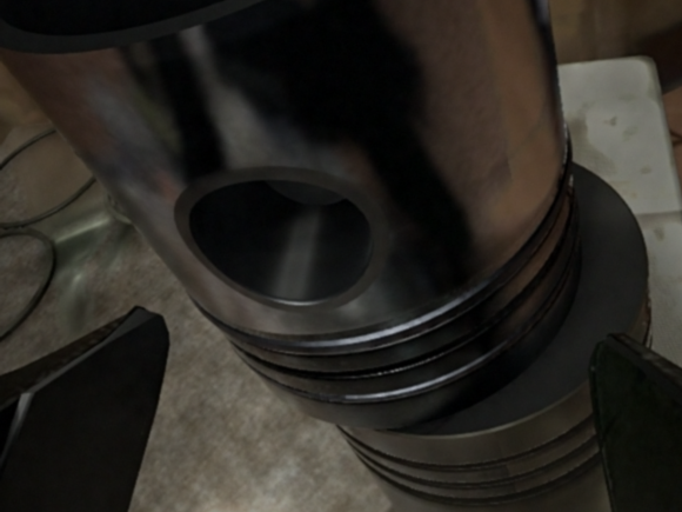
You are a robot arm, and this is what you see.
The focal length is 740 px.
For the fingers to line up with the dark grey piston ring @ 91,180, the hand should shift 0.21 m to the left.
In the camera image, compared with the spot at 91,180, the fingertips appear lower.
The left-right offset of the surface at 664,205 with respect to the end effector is 0.14 m to the right.
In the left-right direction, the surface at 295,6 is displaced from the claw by 0.01 m to the left.
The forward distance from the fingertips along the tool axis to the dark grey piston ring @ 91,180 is 0.29 m.
